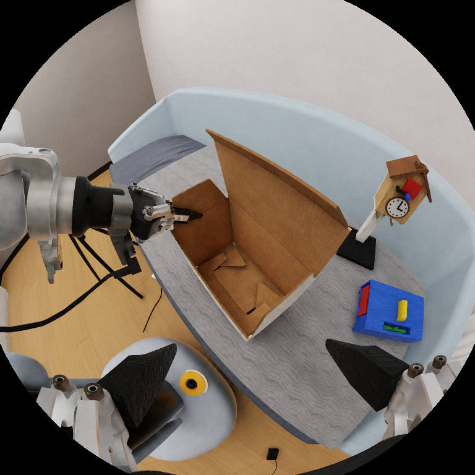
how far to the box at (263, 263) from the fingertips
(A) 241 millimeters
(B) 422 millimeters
(A)
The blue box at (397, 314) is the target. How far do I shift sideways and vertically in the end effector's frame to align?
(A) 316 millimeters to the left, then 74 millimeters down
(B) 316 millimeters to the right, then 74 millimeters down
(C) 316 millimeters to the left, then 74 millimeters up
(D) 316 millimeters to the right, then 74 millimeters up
(B)
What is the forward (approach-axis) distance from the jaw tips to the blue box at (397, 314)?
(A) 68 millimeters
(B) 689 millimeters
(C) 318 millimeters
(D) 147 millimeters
(D)
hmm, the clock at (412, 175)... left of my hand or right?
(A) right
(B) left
(A)
